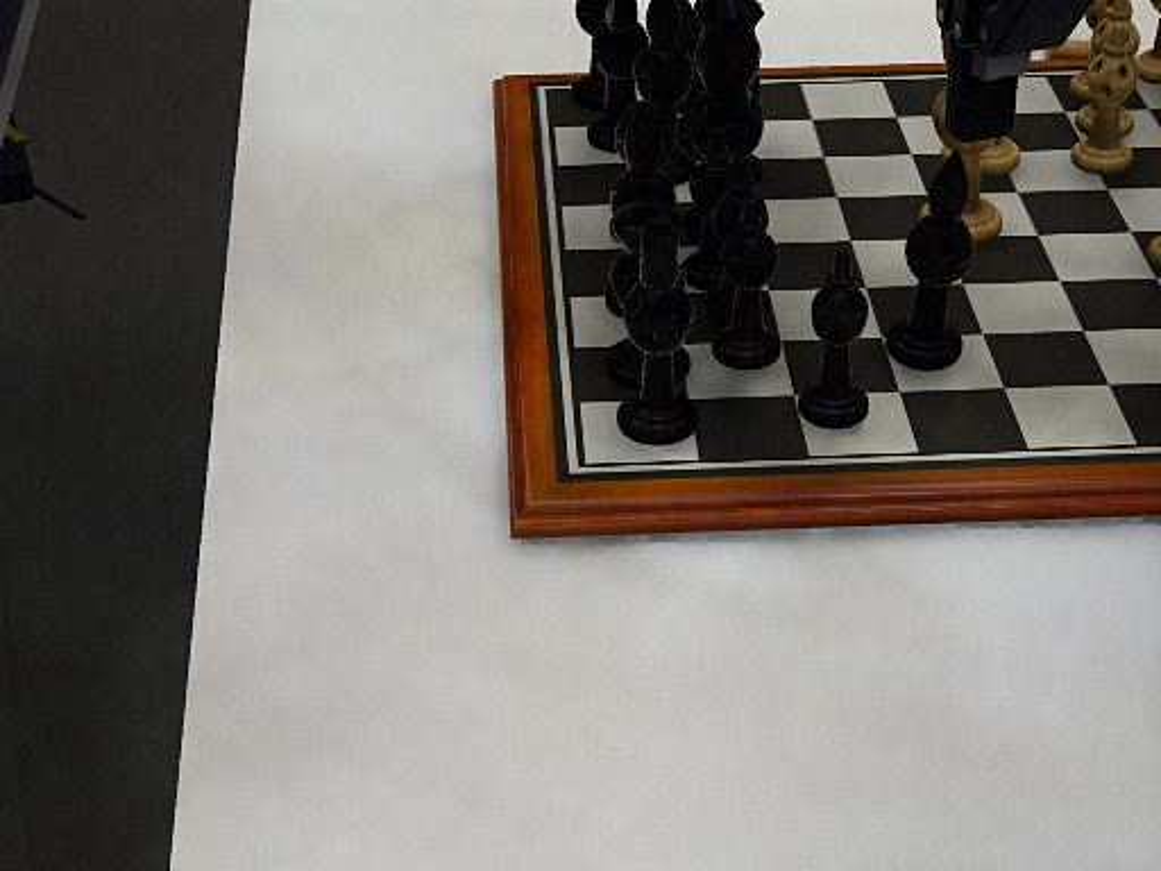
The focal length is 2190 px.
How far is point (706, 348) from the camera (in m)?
0.851
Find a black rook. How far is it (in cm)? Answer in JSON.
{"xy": [665, 413], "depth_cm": 79.3}
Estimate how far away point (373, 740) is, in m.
0.681
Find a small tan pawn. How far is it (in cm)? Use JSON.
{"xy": [1121, 80], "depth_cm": 94.9}
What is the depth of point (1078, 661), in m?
0.710
